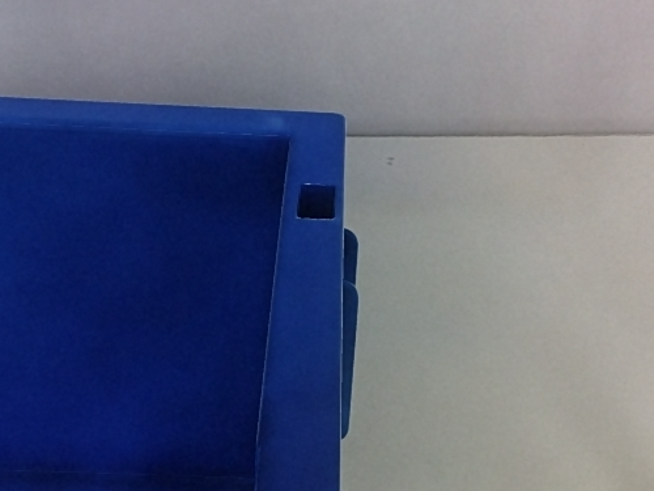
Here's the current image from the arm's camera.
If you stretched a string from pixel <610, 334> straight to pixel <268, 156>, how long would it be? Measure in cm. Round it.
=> about 17 centimeters
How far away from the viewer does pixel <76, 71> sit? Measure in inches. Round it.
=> about 16 inches
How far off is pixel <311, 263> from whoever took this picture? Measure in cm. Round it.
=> about 17 centimeters
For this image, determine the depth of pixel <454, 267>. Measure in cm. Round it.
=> about 36 centimeters
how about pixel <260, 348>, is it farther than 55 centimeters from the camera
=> no
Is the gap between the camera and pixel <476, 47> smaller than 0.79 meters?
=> yes
